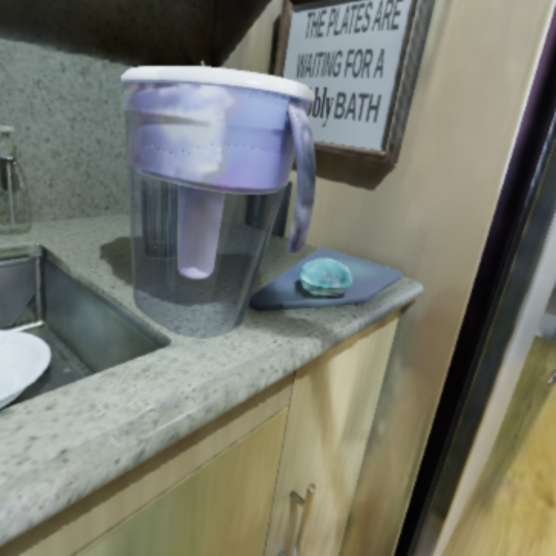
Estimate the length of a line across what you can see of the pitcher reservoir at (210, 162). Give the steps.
True size ≈ 15.6 cm
Edge pixels: (133, 152), (289, 174)
Size in the image = √((289 - 133)² + (174 - 152)²) = 158 px
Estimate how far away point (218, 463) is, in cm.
41.2
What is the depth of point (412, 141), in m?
0.649
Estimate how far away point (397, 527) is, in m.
0.783
